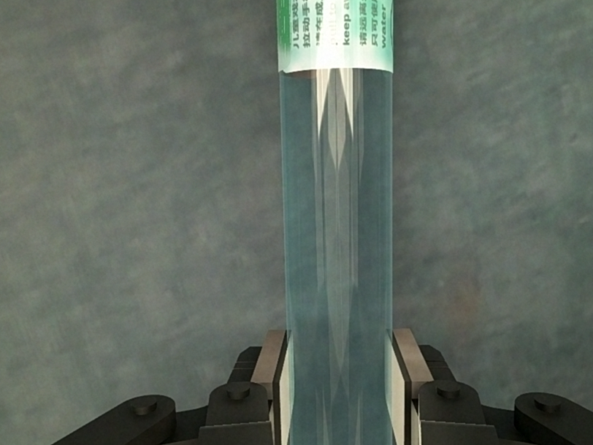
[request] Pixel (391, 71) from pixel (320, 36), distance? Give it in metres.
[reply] 0.020 m
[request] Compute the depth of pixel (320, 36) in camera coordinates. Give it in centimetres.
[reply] 12.1 cm
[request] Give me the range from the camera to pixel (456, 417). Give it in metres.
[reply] 0.102 m
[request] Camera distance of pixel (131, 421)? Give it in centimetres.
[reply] 10.4 cm
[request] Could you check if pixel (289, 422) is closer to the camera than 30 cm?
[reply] yes
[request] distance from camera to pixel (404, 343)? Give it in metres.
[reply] 0.141 m
